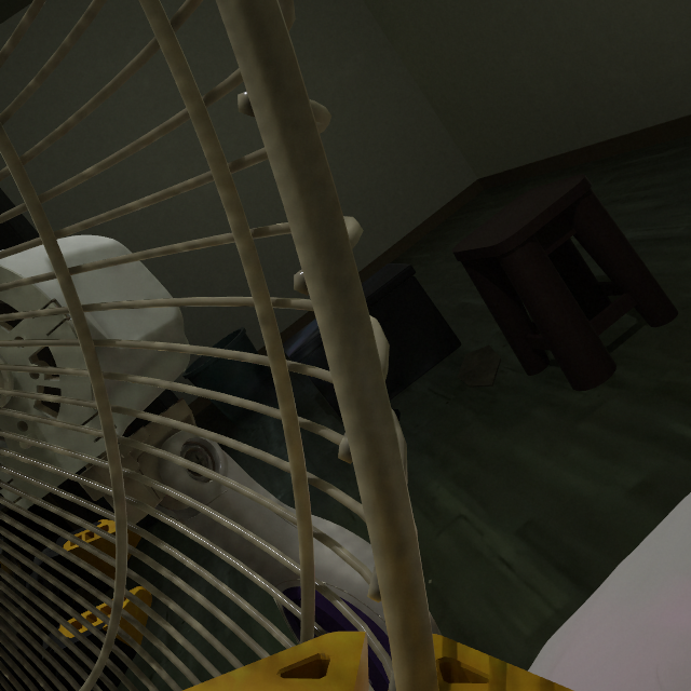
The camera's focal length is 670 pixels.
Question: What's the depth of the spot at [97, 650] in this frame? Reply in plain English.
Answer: The camera is separated from the spot at [97, 650] by 16.7 cm.

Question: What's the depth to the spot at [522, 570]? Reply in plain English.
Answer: The estimated depth of the spot at [522, 570] from the camera is 132.7 cm.

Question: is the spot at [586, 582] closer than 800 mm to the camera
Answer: nope

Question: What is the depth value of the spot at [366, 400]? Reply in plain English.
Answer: From the lens, the spot at [366, 400] is about 3.9 cm away.

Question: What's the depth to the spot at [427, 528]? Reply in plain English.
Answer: From where the picture was taken, the spot at [427, 528] is about 166.8 cm away.

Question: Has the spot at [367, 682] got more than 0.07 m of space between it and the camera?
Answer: yep

